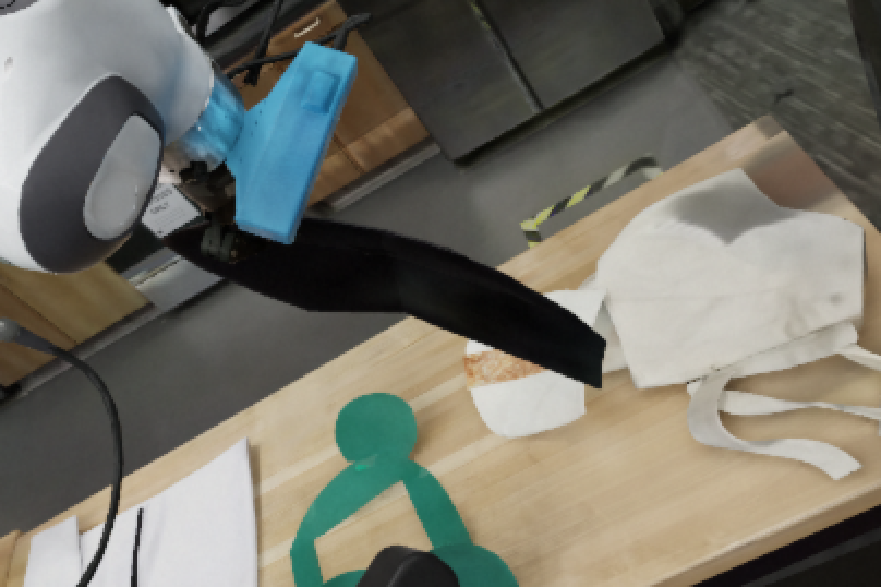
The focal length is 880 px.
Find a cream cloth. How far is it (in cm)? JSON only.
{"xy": [720, 243], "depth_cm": 111.5}
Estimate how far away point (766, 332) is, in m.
1.033
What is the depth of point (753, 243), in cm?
108.5
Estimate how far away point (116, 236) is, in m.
0.486
